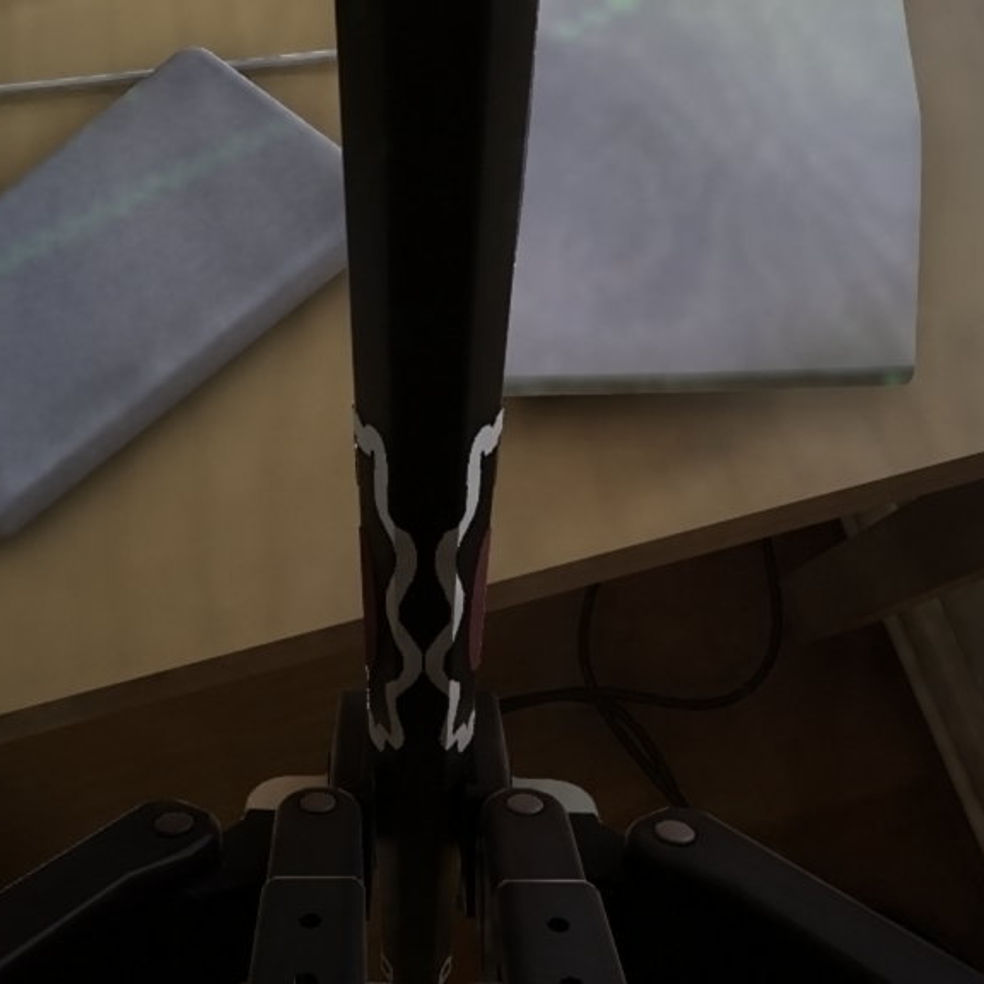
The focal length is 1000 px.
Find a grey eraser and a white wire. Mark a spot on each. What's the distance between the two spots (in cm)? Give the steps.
Grey eraser: pixel (156, 272), depth ≈ 19.7 cm
White wire: pixel (123, 77), depth ≈ 22.6 cm
Offset in the image plane ≈ 5.3 cm
Depth offset = 22.6 - 19.7 = 2.9 cm
Total distance = √(offset in the image plane² + depth offset²) = √(5.3² + 2.9²) = 6.0 cm
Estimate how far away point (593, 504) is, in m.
0.198
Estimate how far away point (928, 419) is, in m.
0.204
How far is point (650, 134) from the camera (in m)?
0.201
